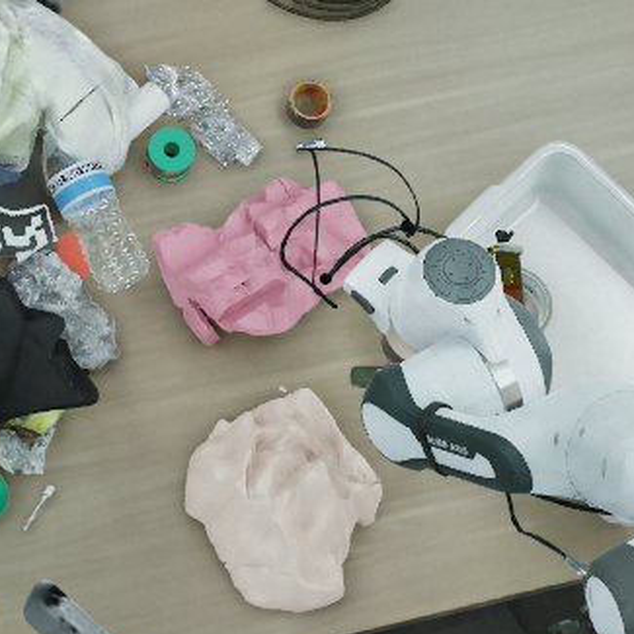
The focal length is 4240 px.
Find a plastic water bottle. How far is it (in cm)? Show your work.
Location: (102, 223)
Endpoints: (55, 136), (129, 284)
Size in the image = √((129 − 55)² + (284 − 136)²) = 165 px
Actual size ≈ 17.2 cm
Depth = focal length × actual size ÷ size in the image = 4240 × 17.2 ÷ 165 = 442.0 cm
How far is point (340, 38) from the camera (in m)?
4.53
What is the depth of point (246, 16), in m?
4.53
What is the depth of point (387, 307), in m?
4.04
